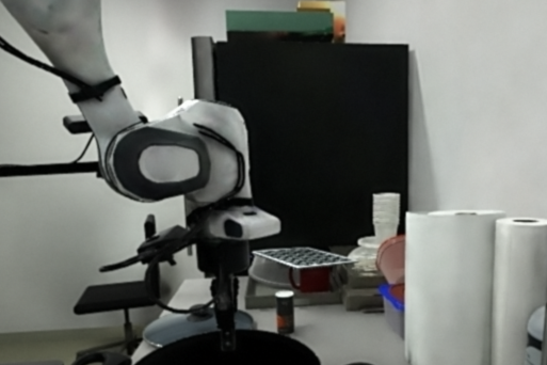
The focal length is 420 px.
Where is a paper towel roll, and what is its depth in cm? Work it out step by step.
Position in the image: (434, 296)
Edge pixels: (405, 294), (492, 297)
Size in the image = √((492 − 405)² + (297 − 294)²) = 87 px
Real size ≈ 15.0 cm
Depth = focal length × real size ÷ size in the image = 420 × 15.0 ÷ 87 = 72.4 cm
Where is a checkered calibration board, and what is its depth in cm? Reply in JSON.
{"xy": [303, 258], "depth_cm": 120.4}
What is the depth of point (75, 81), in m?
0.528
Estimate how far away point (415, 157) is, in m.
1.463
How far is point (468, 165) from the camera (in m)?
1.074
